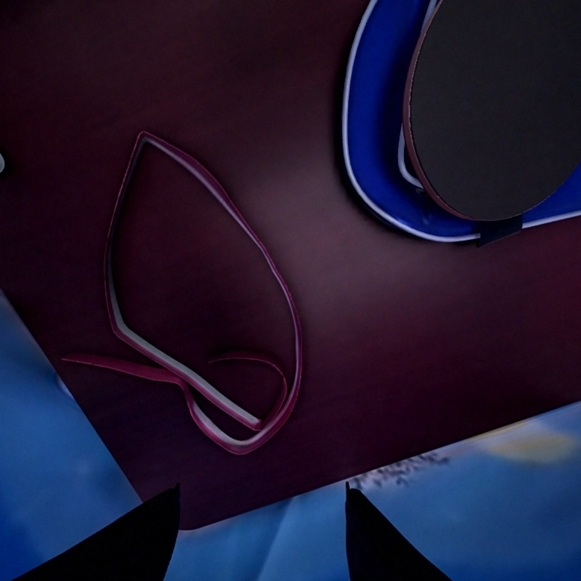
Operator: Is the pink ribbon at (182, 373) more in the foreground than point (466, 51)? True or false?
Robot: false
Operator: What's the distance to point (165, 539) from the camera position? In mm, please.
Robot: 73 millimetres
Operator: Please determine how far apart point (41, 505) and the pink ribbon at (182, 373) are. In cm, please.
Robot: 18.3 centimetres
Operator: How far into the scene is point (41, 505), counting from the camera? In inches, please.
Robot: 9.8 inches
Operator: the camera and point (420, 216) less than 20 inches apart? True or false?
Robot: true
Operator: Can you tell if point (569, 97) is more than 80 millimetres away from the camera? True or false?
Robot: true
